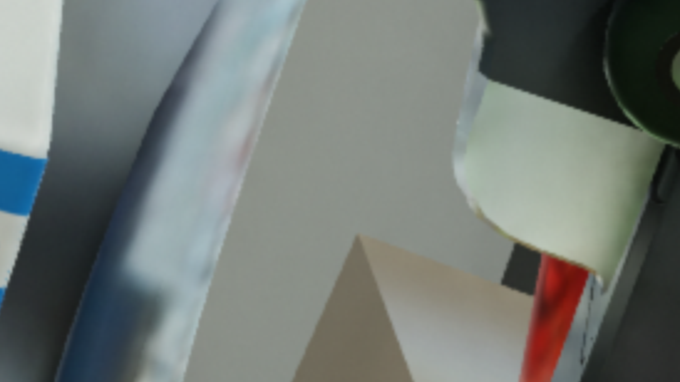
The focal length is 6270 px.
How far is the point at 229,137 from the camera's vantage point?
1.31 m

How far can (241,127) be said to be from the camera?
1.32 meters

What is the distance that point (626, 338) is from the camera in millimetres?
377

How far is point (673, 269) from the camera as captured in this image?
374mm

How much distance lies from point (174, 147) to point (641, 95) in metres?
0.95

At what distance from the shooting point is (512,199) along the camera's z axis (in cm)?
37.6

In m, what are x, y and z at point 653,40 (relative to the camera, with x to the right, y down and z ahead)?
(0.018, -0.009, 0.365)

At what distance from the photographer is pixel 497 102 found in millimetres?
374

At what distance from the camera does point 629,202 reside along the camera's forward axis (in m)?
0.38

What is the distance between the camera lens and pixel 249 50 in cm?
131.4

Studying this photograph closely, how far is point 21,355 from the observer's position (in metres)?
1.33

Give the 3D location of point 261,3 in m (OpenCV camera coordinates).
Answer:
(-0.016, -0.039, 1.313)

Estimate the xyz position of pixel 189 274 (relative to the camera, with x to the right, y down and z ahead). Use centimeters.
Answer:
(-3.1, 1.7, 131.4)
